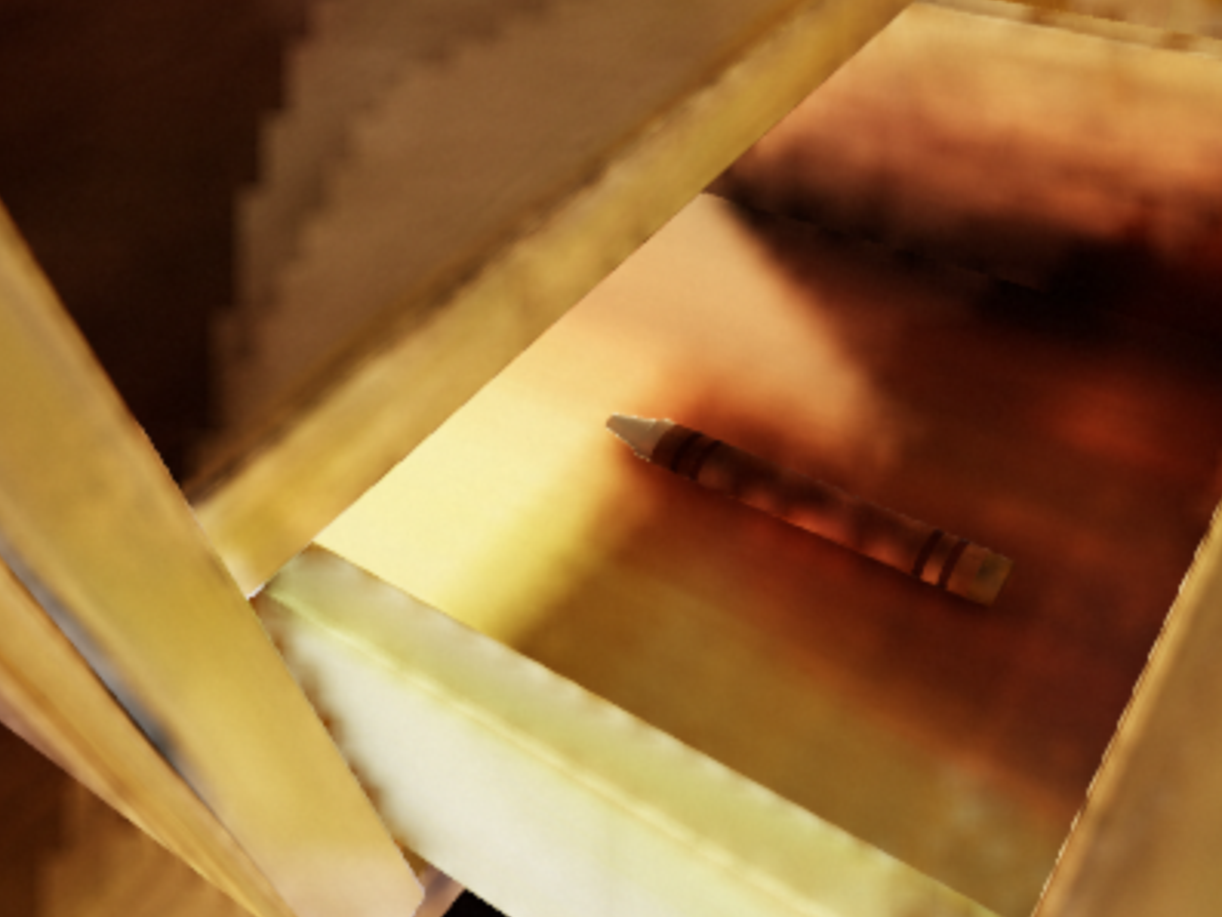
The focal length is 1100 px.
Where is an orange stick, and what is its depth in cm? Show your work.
Position in the image: (940, 549)
Endpoints: (606, 422), (1009, 586)
Apparent span = √((1009 - 606)² + (586 - 422)²) = 435 px
Real span ≈ 8.8 cm
Distance = focal length × real span / apparent span = 1100 × 8.8 / 435 = 22.3 cm
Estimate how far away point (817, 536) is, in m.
0.214
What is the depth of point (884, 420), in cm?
23.6
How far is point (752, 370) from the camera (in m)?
0.251
